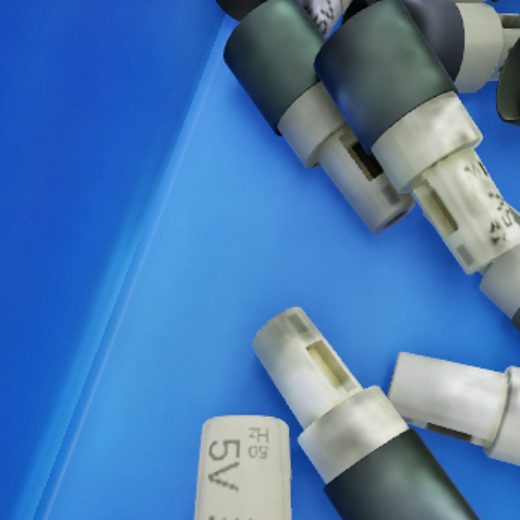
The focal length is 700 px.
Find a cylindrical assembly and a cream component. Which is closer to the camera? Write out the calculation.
Cylindrical assembly: pixel (400, 504), depth ≈ 12.8 cm
Cream component: pixel (240, 477), depth ≈ 10.8 cm
Compare the depths: 10.8 < 12.8
Closer to the camera: cream component
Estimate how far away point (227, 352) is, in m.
0.159
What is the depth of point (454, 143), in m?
0.140
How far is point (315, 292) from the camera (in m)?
0.164
